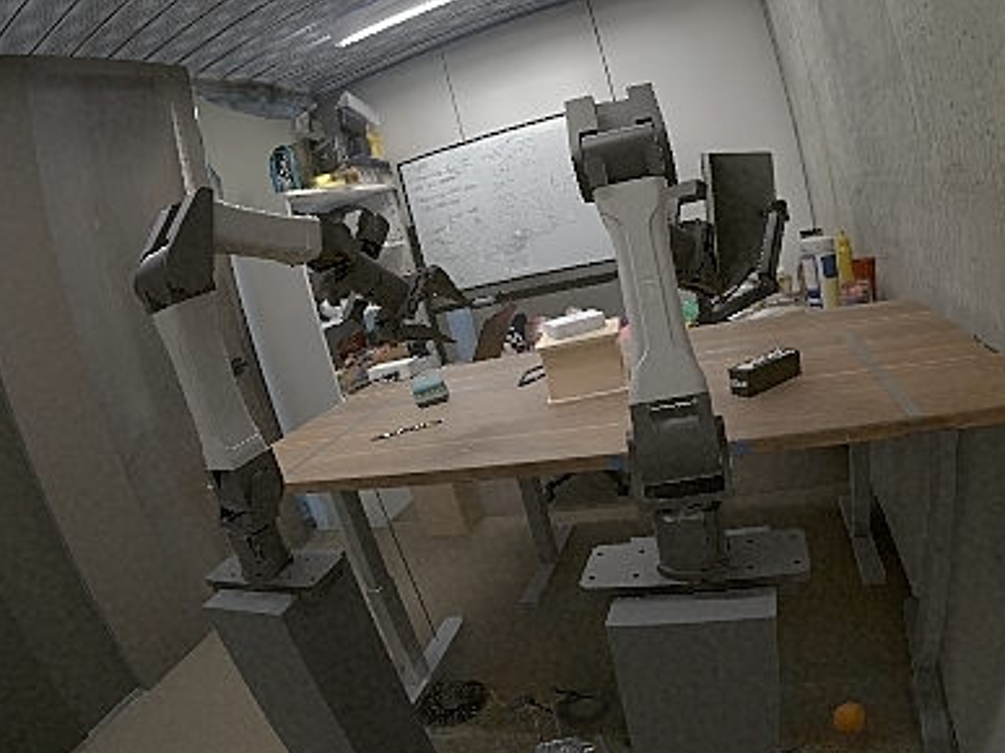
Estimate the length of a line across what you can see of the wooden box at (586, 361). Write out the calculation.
Actual size ≈ 13.8 cm
Edges: (545, 369), (622, 355)
Apparent size = sqrt((622 - 545)^2 + (369 - 355)^2) = 78 px
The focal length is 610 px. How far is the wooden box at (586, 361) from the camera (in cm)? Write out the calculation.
Depth = focal length * actual size / apparent size = 610 * 13.8 / 78 = 107.9 cm
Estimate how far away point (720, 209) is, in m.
1.528
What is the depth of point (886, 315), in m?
1.164
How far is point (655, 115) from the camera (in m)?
0.508
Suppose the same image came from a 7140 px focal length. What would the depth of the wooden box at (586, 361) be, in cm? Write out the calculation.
Depth = focal length * actual size / apparent size = 7140 * 13.8 / 78 = 1263.2 cm
